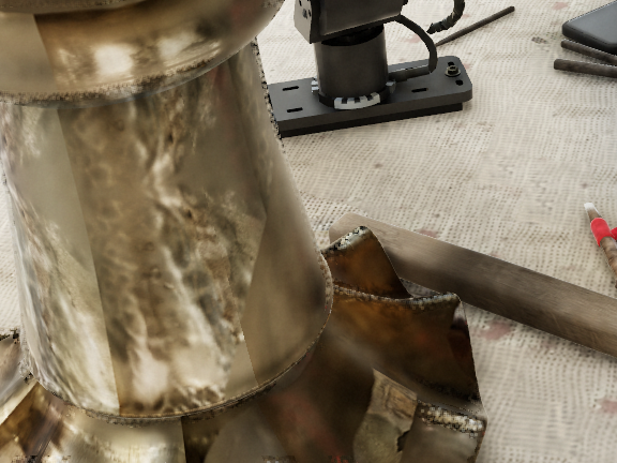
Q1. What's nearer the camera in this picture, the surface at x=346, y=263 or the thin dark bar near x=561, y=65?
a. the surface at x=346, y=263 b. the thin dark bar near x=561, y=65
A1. a

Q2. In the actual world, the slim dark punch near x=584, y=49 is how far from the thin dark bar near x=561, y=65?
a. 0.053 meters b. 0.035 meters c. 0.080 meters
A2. b

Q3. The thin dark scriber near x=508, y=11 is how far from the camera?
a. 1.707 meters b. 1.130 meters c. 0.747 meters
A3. b

